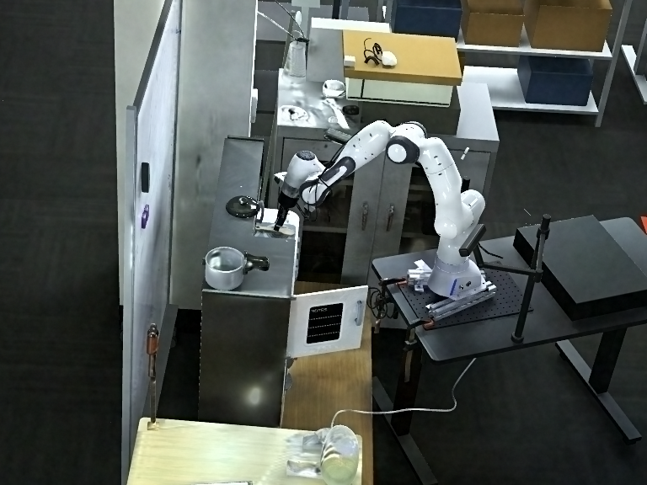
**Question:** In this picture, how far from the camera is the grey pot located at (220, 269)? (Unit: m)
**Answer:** 4.3 m

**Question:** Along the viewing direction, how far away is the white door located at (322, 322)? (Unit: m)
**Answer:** 4.3 m

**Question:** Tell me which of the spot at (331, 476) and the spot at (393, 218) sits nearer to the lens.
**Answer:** The spot at (331, 476)

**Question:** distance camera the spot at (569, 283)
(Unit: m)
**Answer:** 5.0 m

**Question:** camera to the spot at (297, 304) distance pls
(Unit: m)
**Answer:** 4.3 m

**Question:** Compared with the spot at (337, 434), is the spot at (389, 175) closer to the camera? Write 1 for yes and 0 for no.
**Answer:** 0

